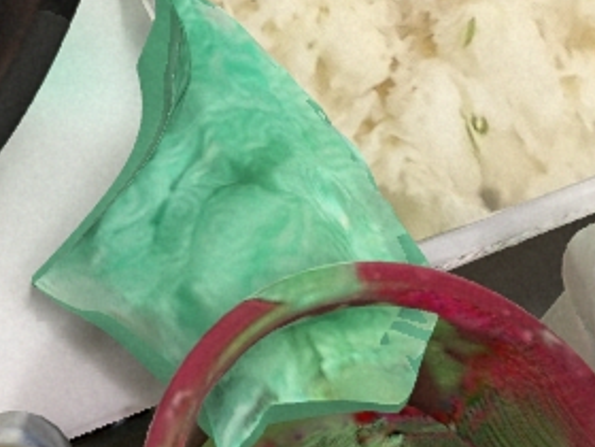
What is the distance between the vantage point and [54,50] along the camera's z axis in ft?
1.517

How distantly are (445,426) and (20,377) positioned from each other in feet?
0.506

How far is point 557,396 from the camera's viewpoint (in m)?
0.498

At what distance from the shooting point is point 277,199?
48.9cm

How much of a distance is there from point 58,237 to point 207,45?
0.084 m

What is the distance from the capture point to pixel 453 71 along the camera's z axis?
1.898 ft

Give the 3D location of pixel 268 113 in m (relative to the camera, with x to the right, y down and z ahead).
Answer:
(-0.010, -0.038, 0.510)

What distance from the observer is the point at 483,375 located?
1.685 feet

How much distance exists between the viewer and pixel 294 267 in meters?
0.485

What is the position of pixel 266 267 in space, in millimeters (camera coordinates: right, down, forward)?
(-10, 14, 481)

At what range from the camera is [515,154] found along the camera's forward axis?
59.5 cm

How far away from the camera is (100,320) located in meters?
0.485

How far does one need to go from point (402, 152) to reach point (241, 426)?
0.148m

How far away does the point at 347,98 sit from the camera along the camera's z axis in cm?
58.5

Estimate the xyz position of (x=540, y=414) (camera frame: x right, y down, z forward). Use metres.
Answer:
(0.082, 0.064, 0.507)
